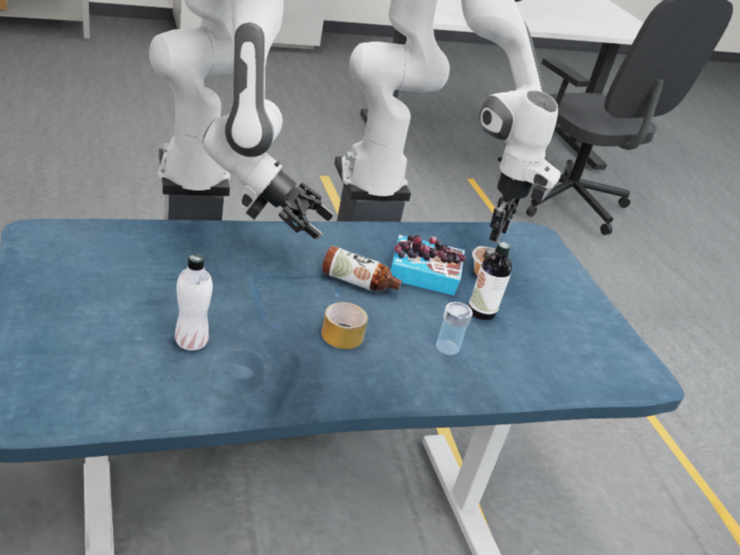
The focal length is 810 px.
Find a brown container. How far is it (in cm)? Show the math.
Position in the image: (367, 271)
Edges: (324, 258), (400, 285)
Size in pixels = √((400 − 324)² + (285 − 258)²) = 81 px
Real size ≈ 18.5 cm
Depth = focal length × real size / size in pixels = 810 × 18.5 / 81 = 185.0 cm
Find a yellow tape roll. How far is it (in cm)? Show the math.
Position in the image: (338, 314)
Edges: (323, 321), (365, 329)
Size in pixels = √((365 − 323)² + (329 − 321)²) = 43 px
Real size ≈ 8.9 cm
Depth = focal length × real size / size in pixels = 810 × 8.9 / 43 = 167.7 cm
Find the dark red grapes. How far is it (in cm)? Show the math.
Position in the image: (417, 241)
Edges: (396, 245), (458, 251)
Size in pixels = √((458 − 396)² + (251 − 245)²) = 62 px
Real size ≈ 15.2 cm
Depth = focal length × real size / size in pixels = 810 × 15.2 / 62 = 198.6 cm
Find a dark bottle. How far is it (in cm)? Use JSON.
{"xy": [496, 275], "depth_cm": 175.8}
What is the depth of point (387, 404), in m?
1.561
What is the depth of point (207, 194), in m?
2.084
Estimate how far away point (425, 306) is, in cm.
184.2
